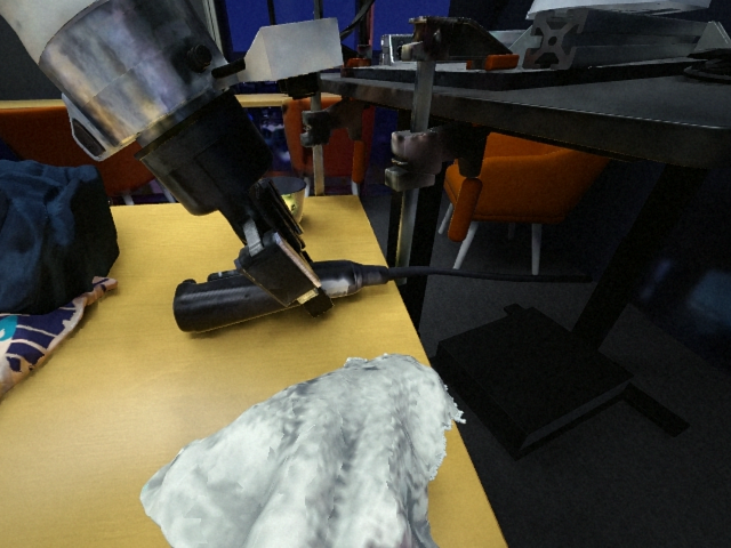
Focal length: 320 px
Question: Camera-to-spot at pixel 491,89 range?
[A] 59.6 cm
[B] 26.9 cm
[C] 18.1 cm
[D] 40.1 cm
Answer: B

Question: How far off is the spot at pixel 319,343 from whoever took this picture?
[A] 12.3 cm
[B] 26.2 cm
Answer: B

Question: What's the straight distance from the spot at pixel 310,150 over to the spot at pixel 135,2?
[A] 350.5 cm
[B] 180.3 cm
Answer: B

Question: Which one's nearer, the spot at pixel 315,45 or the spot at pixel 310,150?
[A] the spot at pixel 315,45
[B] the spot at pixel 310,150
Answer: A

